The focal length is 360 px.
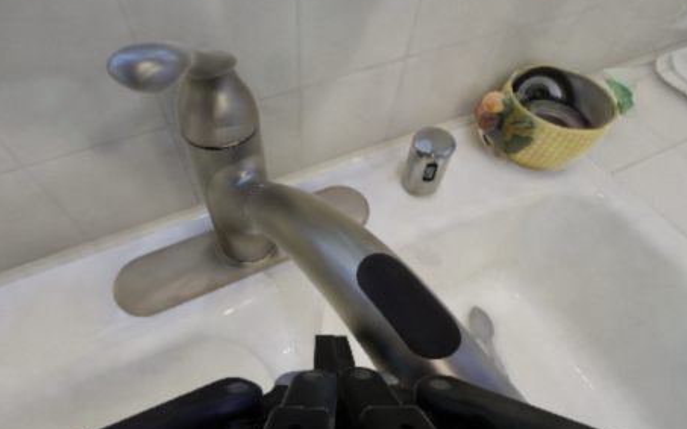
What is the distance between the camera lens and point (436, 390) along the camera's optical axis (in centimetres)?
8.5

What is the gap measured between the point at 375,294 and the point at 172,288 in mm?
256

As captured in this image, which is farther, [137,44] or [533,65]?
[533,65]

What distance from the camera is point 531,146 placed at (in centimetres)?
42.5

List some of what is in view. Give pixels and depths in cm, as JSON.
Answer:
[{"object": "yellow container", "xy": [498, 112], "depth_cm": 43.2}, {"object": "faucet", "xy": [379, 306], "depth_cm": 12.2}]

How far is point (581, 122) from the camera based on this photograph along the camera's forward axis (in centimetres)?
44.4

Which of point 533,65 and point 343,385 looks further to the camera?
point 533,65

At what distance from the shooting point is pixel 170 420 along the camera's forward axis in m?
0.067

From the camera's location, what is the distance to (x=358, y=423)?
7.1 cm

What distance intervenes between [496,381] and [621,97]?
492 millimetres

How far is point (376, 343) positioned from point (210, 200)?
0.618 ft

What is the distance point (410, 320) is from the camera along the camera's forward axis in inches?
4.65

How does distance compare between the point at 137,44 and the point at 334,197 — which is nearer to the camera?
the point at 137,44

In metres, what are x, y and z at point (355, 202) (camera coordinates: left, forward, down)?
(-0.009, 0.391, -0.011)

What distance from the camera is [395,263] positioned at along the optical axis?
5.29 inches

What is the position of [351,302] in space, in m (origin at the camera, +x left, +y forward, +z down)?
(-0.002, 0.128, 0.032)

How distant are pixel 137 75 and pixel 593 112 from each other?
49.6cm

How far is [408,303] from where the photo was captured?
0.121m
